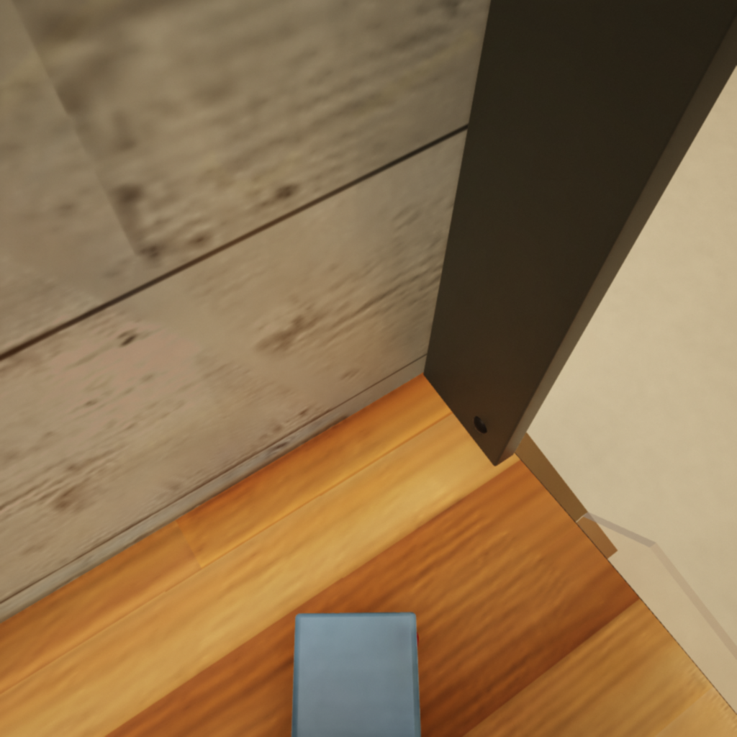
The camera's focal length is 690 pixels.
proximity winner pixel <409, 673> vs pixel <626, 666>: pixel <409, 673>
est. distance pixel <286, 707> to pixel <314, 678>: 0.061 metres
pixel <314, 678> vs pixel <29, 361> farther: pixel <314, 678>
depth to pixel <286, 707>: 0.210 metres
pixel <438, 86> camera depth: 0.137 metres
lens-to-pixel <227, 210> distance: 0.130 metres
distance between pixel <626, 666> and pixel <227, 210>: 0.185 metres
